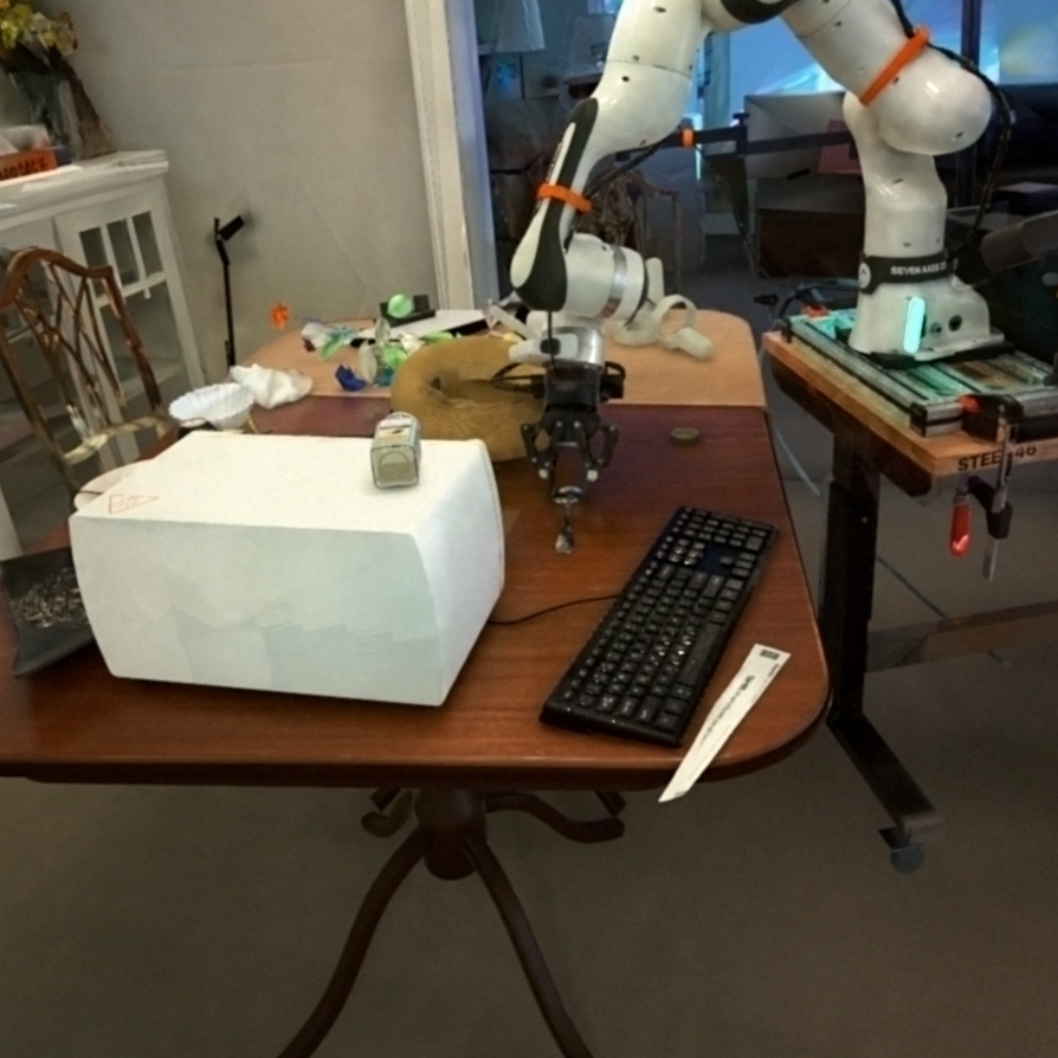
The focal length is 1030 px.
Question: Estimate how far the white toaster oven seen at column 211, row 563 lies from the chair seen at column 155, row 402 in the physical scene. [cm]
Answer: I'd say 186.3 centimeters.

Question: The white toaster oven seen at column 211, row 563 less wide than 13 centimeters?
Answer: nope

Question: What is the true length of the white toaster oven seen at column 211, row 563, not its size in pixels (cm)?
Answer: I'd guess 42.2 centimeters.

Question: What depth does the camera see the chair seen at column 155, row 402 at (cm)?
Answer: Somewhere near 264.6 centimeters.

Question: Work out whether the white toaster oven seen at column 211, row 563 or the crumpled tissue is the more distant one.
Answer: The crumpled tissue is the more distant one.

